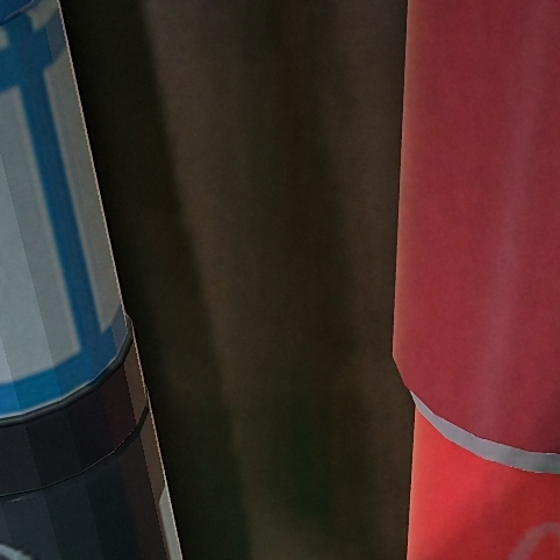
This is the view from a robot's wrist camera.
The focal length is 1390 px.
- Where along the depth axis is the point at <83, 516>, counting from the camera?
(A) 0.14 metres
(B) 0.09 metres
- (B)
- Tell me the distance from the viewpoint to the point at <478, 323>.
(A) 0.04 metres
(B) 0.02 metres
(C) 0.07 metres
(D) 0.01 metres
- (C)
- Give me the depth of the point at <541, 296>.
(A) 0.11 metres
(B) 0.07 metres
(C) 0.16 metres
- (B)
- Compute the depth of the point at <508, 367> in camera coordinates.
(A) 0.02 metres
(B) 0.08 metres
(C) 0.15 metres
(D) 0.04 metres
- (B)
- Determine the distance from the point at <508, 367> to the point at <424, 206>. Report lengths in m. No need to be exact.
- 0.01 metres
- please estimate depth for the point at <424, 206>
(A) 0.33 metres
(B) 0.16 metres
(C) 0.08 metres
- (C)
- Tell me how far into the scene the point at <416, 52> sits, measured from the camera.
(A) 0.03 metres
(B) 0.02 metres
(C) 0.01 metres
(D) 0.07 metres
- (D)
